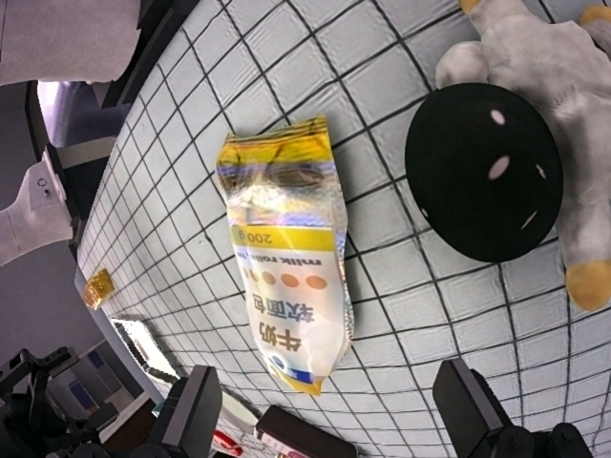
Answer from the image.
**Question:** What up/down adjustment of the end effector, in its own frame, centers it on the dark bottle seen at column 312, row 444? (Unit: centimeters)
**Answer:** In gripper coordinates, the vertical correction needed to align with the dark bottle seen at column 312, row 444 is 26.9cm down.

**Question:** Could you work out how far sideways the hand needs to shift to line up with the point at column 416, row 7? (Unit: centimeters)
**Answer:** Just about 5.5cm to the right.

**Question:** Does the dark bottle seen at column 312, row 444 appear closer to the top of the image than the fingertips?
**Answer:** No.

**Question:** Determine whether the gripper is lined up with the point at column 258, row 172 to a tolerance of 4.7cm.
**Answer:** no

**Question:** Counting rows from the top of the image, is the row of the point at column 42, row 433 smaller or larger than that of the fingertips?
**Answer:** The row number is larger for the point at column 42, row 433.

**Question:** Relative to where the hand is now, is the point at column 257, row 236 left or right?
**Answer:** Left for the point at column 257, row 236.

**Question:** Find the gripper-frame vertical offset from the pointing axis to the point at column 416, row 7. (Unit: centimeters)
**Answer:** The gripper's vertical error to the point at column 416, row 7, expressed in its own frame, is 17.0cm up.

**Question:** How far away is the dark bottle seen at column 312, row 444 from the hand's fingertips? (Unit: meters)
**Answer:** The fingertips are 0.295m from the dark bottle seen at column 312, row 444.

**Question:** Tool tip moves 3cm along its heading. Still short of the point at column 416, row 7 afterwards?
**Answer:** yes

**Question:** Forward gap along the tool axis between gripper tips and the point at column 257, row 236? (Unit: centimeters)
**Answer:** Around 8.6cm forward.

